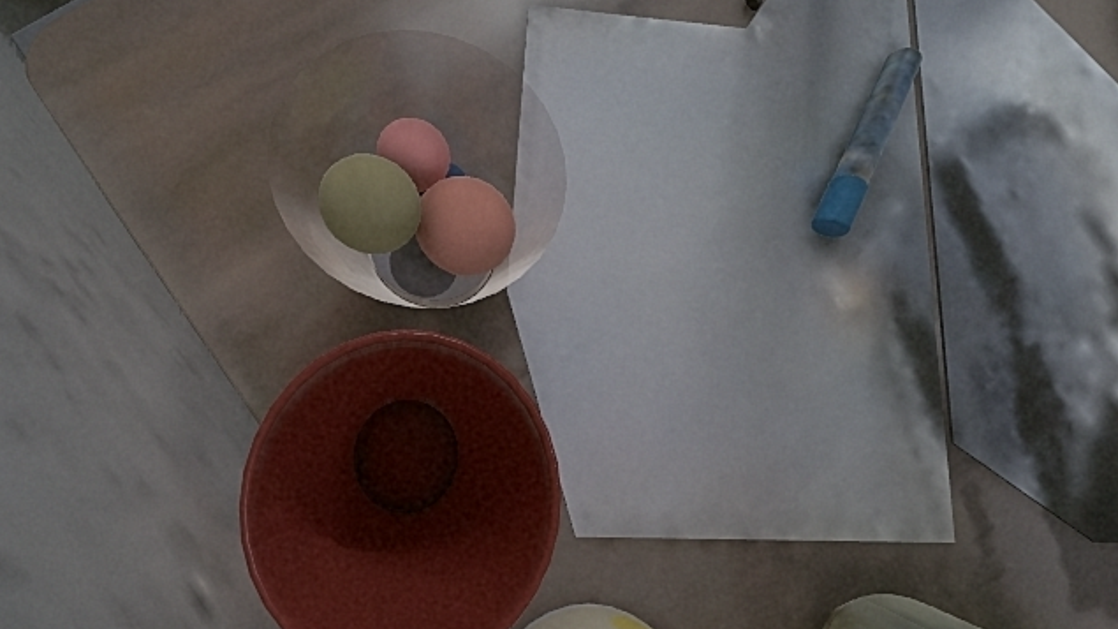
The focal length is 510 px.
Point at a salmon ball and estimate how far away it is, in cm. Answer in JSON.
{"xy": [467, 208], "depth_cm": 18.3}
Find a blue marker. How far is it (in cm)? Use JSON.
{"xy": [872, 131], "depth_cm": 26.2}
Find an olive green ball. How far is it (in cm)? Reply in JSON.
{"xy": [372, 187], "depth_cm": 17.0}
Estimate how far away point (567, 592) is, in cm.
25.0
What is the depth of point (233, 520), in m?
0.18
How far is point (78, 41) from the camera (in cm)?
25.7
